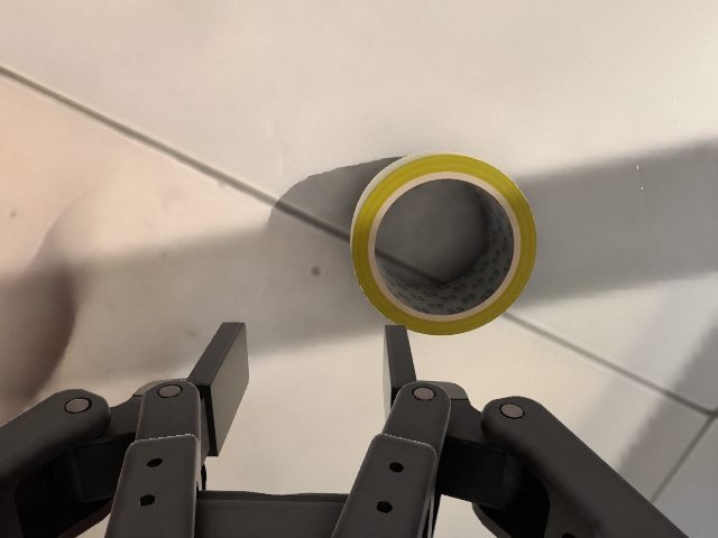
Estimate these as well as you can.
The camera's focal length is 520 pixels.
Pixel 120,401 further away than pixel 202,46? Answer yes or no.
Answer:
yes
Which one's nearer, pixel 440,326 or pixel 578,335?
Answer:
pixel 440,326
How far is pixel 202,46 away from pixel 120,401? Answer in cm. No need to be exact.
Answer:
24 cm
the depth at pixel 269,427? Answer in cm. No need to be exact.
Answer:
36 cm
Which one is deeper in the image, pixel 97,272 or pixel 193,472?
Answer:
pixel 97,272
